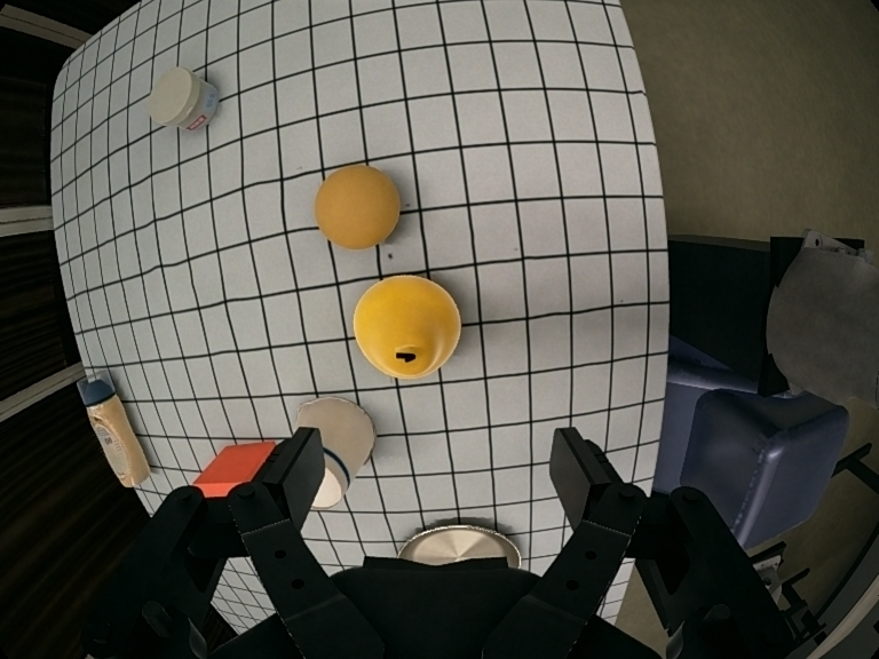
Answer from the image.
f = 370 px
What does the yellow pear measure across in m? Reply in plain English.
About 0.073 metres across.
How far away does the yellow pear sit from the point where this was shot in m? Reply in plain English.
That's 0.218 metres.
What's the depth of the white jar at (207, 92) in this frame in m? Reply in plain English.
Approximately 0.233 metres.
